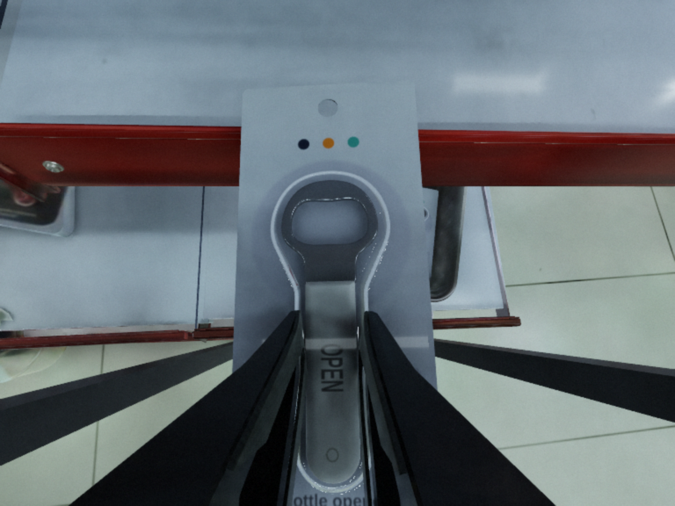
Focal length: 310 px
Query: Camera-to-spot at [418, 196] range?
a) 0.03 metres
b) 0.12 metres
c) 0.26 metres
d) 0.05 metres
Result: b
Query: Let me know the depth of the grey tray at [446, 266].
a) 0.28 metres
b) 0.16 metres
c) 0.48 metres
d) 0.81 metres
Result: c
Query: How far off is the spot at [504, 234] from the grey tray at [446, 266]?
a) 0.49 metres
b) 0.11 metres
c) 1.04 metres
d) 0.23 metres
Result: c
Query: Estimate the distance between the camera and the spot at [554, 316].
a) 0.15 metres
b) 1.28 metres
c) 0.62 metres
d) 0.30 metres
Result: b
